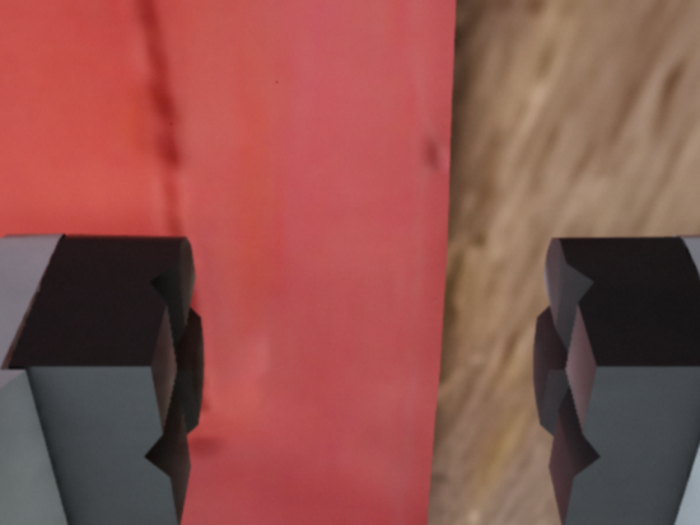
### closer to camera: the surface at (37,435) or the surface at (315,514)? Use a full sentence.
From the camera's viewpoint, the closer of the surface at (37,435) and the surface at (315,514) is the surface at (37,435).

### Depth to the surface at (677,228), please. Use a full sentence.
The camera sees the surface at (677,228) at a depth of 10.8 cm.

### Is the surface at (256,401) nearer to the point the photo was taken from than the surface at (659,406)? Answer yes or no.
no

